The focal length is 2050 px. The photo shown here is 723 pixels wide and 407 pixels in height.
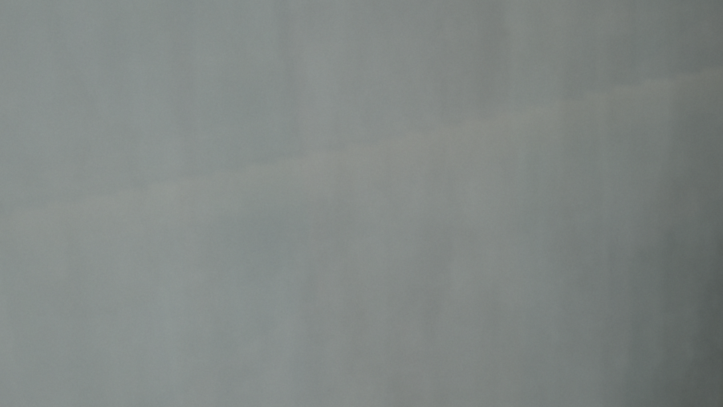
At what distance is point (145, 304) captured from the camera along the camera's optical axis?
0.313 m

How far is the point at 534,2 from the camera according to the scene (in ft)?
1.015

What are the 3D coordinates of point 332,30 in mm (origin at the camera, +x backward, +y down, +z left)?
(-299, -25, 4)

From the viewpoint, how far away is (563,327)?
346 mm

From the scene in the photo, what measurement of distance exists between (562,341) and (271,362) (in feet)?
0.173

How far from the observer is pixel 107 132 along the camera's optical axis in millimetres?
295

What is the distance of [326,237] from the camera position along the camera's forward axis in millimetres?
318

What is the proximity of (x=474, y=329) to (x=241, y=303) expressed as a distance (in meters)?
0.043

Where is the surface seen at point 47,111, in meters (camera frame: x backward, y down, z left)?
(-0.289, -0.013, 0.044)

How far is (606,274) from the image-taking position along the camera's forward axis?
1.127ft

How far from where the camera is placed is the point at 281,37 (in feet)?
0.973

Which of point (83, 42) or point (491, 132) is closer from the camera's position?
point (83, 42)

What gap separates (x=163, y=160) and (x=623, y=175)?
79 millimetres

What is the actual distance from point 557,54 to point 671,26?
0.064 ft

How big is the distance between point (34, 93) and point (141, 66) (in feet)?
0.051

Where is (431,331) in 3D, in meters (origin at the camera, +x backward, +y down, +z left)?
(-0.336, 0.021, -0.011)

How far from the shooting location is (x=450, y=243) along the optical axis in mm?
328

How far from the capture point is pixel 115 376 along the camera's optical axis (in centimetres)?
31.8

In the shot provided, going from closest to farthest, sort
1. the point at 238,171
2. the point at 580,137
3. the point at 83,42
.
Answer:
the point at 83,42, the point at 238,171, the point at 580,137

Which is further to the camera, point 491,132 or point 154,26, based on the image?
point 491,132

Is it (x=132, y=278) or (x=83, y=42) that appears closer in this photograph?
(x=83, y=42)

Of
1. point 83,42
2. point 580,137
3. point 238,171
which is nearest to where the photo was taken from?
point 83,42

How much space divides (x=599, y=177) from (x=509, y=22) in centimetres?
3.6
